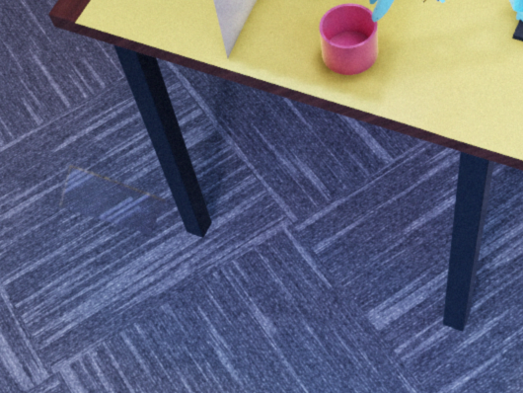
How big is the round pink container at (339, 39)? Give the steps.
Physical span ≈ 9.8 cm
Edge pixels: (348, 4), (348, 75)
Span in pixels = 75 − 4 = 71 px
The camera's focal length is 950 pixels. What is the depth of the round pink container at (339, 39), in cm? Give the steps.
Depth = focal length × physical span / span in pixels = 950 × 9.8 / 71 = 131.1 cm
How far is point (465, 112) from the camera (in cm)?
129.4
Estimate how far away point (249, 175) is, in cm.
217.1
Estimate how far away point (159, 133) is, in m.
1.77
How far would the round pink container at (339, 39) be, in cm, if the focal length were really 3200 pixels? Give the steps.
Depth = focal length × physical span / span in pixels = 3200 × 9.8 / 71 = 441.7 cm
